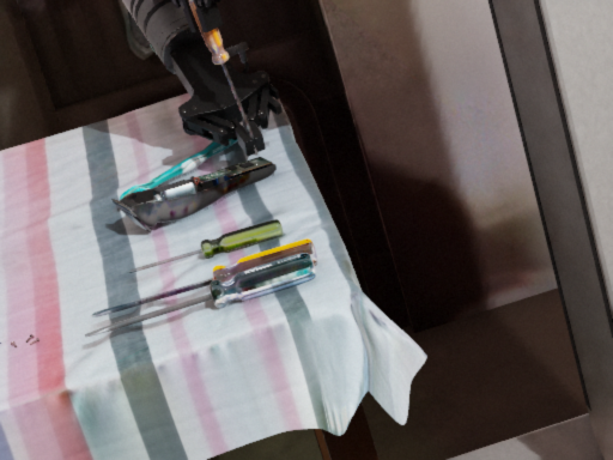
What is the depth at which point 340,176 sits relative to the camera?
2826 millimetres

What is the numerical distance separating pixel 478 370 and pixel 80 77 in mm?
691

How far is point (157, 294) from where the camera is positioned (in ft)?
5.04

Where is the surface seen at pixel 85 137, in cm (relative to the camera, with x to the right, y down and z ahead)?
(-22.3, -9.4, 197.9)

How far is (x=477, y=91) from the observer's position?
2.79 m

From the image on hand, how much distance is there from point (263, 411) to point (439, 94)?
4.505 ft

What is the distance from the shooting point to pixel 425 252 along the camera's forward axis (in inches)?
113.09

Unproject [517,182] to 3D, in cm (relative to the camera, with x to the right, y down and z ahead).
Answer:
(30.8, -6.9, 285.5)

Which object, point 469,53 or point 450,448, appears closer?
point 450,448

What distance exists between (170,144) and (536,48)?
429 millimetres

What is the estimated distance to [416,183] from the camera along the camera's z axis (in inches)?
111.49

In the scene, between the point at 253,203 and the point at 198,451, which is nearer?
the point at 198,451

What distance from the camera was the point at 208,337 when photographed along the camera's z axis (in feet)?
4.82

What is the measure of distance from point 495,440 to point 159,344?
3.822 feet

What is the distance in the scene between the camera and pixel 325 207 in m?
1.64

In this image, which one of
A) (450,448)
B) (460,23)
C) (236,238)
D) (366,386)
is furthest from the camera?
(460,23)

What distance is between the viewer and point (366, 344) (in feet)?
4.79
